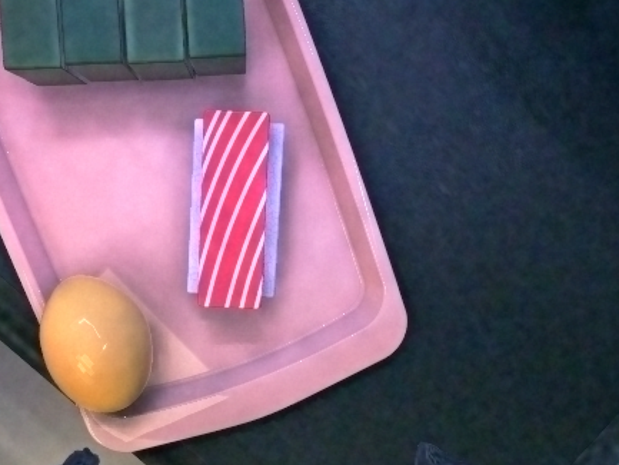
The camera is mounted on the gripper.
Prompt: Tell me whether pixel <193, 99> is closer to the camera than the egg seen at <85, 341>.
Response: no

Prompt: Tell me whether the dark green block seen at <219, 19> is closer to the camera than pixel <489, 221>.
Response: yes

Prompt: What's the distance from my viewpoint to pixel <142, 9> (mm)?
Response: 204 mm.

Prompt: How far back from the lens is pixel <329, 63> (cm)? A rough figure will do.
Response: It's about 25 cm away.

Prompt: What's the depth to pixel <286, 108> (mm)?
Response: About 251 mm from the camera.

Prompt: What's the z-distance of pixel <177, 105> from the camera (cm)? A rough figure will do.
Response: 24 cm or so.

